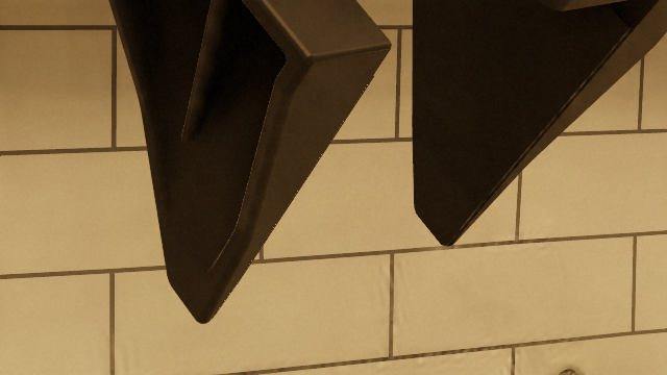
is the camera less than 16 inches away from pixel (573, 209)

No

What is the distance between pixel (417, 357) and pixel (247, 132), measured point to point?

About 11.4 inches

From where this photo was taken, how far away is pixel (72, 18)?

About 20.4 inches

Pixel (247, 132) is how far from the camera?

About 12.2 inches

